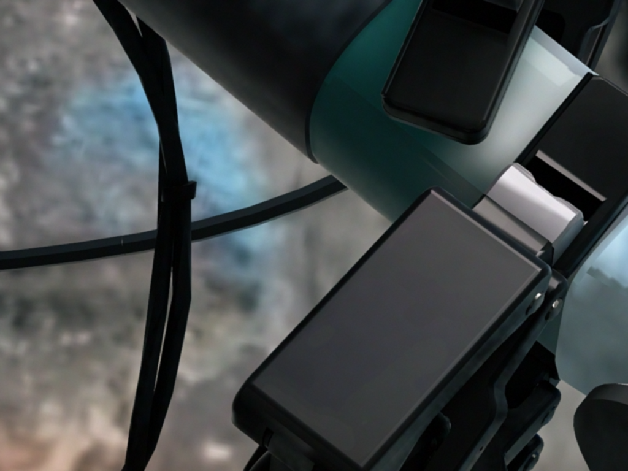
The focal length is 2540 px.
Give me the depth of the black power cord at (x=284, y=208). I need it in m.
0.767

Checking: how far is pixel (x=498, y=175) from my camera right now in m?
0.473

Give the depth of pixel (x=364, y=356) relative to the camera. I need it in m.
0.440

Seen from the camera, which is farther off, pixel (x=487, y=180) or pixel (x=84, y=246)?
pixel (x=84, y=246)

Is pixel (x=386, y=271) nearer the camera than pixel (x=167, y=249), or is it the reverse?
pixel (x=386, y=271)

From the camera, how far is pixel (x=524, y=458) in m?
0.549

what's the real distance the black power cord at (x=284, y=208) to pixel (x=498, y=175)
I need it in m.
0.297

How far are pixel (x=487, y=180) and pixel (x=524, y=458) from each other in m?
0.080

